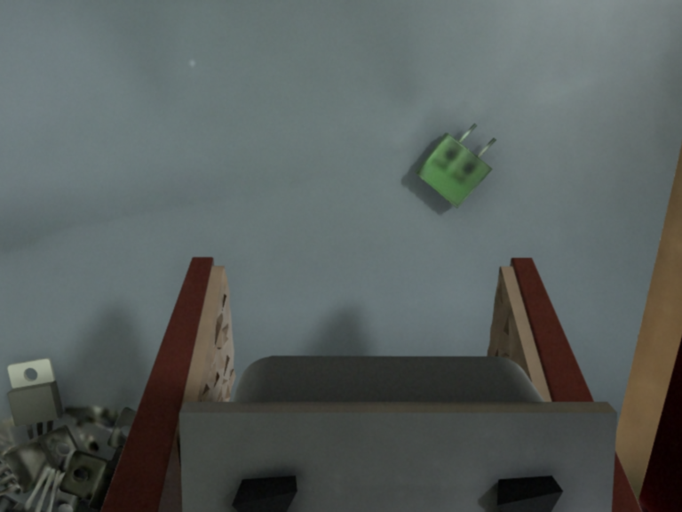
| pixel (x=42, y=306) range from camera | 8 inches |
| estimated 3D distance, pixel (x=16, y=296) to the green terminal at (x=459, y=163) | 4 inches |
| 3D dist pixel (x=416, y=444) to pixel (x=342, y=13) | 6 inches |
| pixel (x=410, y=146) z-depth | 8 inches |
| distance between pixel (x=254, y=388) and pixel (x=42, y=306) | 6 inches |
